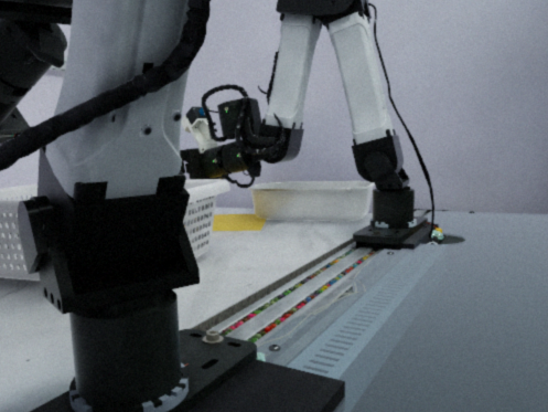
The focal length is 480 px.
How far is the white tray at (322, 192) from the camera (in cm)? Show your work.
Actual span ≈ 23.8 cm
Opposite edges: (252, 201), (370, 201)
Span in the image = 370 − 252 = 118 px
Depth = focal length × actual span / span in the image = 480 × 23.8 / 118 = 96.8 cm
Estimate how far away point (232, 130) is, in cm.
85.9
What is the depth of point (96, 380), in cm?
25.7
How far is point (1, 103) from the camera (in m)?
0.421
